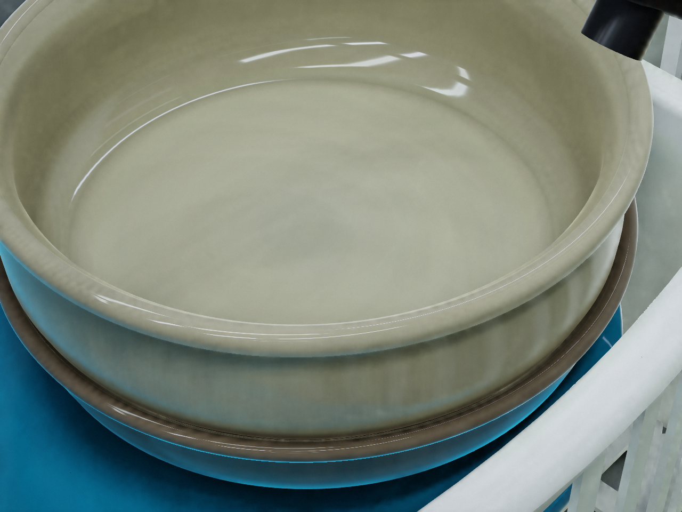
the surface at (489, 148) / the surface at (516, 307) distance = 86 mm
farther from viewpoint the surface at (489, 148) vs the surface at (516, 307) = The surface at (489, 148)
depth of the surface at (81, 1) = 526 mm
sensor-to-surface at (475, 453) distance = 510 mm
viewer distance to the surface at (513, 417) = 488 mm
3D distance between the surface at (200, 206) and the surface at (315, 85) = 51 mm
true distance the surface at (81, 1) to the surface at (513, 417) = 138 mm
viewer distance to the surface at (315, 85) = 557 mm
